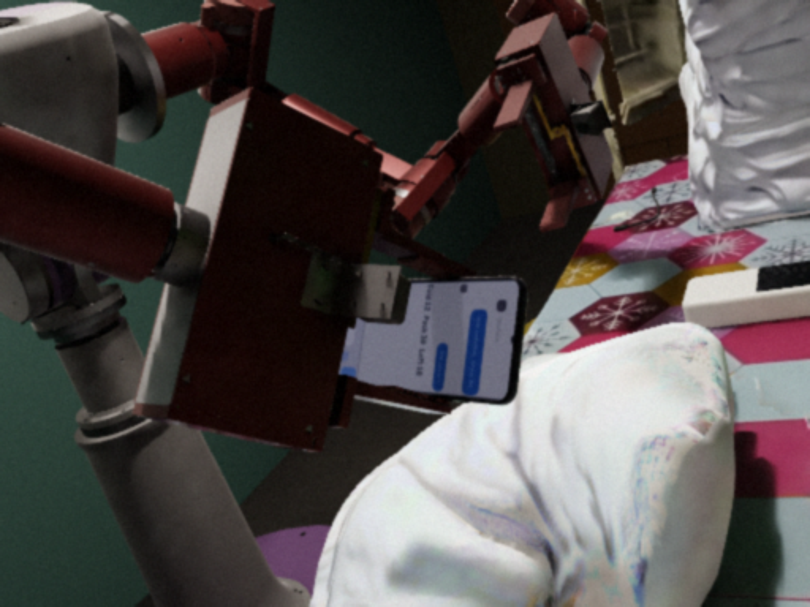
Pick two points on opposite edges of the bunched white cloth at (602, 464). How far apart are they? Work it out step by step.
True size ≈ 23.6 cm
Opposite edges: (401, 464), (735, 464)
Size in the image = 735 - 401 = 334 px
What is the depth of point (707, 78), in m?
0.991
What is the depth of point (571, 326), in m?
0.938
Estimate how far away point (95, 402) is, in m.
1.153
